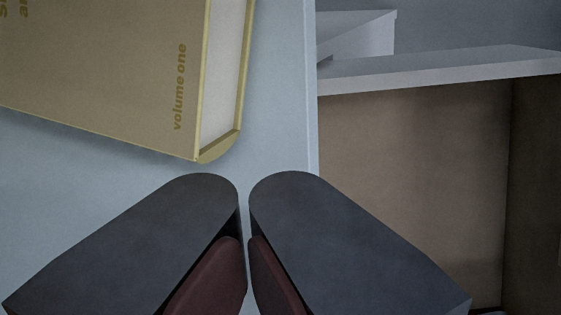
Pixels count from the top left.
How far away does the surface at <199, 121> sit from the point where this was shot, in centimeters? 18.8 centimeters
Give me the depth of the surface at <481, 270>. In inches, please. 21.9 inches
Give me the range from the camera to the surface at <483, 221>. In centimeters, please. 53.9 centimeters
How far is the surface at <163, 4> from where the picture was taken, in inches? 6.9 inches
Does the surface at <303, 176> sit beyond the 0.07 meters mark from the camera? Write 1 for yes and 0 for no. 1
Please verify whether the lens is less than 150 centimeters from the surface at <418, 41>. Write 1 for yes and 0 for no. 1
